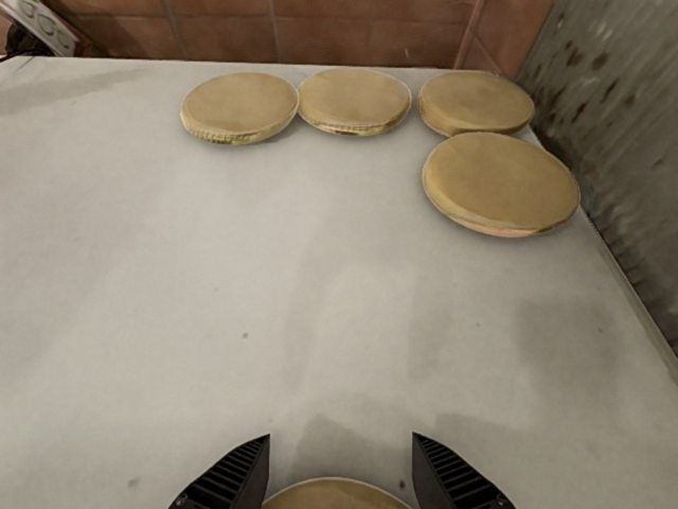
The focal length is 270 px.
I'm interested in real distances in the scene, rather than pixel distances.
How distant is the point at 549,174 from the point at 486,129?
88mm

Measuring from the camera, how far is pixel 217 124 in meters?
0.310

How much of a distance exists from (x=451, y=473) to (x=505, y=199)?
22.9cm

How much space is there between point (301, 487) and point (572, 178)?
347 mm

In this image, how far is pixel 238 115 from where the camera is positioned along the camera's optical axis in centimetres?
32.1

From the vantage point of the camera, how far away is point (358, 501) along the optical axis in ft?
0.445

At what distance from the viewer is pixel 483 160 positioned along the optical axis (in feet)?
0.931

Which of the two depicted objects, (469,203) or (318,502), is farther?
(469,203)

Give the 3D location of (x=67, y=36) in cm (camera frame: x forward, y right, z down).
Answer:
(49.9, -50.3, -40.3)

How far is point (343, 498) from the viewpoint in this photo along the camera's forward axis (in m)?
0.136

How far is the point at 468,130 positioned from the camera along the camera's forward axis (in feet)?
1.044

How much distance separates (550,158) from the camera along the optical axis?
287 millimetres

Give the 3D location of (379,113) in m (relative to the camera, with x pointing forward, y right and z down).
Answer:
(0.333, 0.050, -0.173)

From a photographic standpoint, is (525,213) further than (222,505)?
Yes

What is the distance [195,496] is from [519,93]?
500 millimetres

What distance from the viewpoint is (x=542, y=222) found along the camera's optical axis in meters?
0.240

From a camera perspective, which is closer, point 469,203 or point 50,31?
point 469,203

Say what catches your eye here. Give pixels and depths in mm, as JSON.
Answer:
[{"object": "yellow dough disc", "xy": [328, 100], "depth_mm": 348}]
